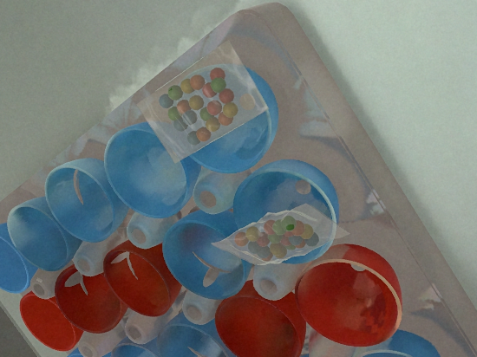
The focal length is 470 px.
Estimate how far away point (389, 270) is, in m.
0.129
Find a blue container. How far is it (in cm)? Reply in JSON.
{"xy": [93, 175], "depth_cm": 15.1}
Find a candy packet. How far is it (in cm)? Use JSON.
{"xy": [286, 237], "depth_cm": 11.6}
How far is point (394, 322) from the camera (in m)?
0.130
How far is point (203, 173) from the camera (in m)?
0.136
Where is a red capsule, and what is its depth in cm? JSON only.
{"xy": [343, 299], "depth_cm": 14.9}
